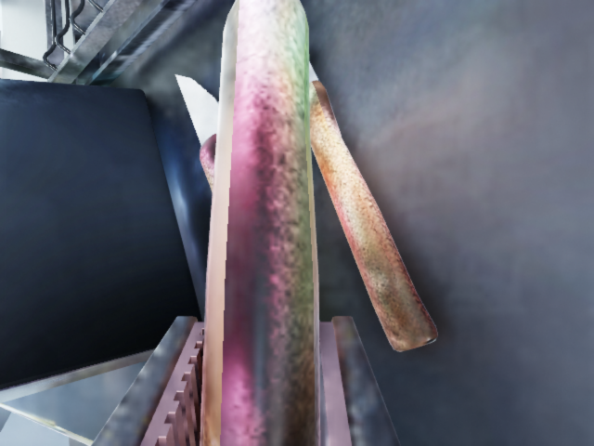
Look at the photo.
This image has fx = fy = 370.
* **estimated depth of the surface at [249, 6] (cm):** 7
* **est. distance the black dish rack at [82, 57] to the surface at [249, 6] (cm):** 25
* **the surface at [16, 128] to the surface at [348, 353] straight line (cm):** 20
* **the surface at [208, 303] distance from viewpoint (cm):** 7
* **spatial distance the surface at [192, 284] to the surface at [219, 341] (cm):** 16
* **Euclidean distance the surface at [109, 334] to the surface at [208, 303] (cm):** 13
